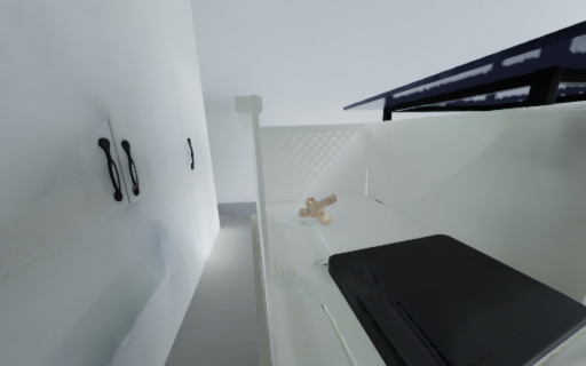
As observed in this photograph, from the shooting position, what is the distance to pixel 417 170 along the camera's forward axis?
14.69 inches

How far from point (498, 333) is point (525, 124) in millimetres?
222

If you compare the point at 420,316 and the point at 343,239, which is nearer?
the point at 420,316

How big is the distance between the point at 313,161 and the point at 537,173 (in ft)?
1.211

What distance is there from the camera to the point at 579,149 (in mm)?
184

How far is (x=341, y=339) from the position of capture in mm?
170

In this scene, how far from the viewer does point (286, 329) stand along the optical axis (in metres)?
0.179

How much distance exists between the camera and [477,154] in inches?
10.56

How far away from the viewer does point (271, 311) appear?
0.102 meters

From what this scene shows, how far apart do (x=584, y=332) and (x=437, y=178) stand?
215 mm

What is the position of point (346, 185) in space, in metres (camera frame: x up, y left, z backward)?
(-0.008, -0.151, -0.543)

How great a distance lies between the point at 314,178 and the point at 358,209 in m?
0.139

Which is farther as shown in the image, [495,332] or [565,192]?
[565,192]

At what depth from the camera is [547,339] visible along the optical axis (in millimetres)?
148

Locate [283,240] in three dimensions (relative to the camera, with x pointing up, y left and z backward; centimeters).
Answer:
(-10.0, 1.7, -33.0)

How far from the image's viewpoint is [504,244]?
250 millimetres

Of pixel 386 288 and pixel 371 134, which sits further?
pixel 371 134

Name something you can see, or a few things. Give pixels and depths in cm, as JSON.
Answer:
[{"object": "black flat slab", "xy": [462, 286], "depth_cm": 20.0}]
